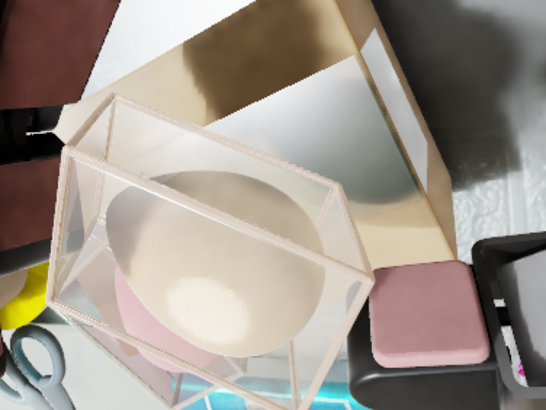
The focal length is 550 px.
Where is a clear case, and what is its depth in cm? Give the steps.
Location: (134, 252)
Edges: (58, 180), (355, 320)
Size in the image = √((355 - 58)² + (320 - 180)²) = 328 px
Real size ≈ 6.9 cm
Distance from the camera = focal length · real size / size in the image = 550 · 6.9 / 328 = 11.6 cm
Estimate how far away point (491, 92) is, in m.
0.245
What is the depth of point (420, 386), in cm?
10.2
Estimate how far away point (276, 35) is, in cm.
18.1
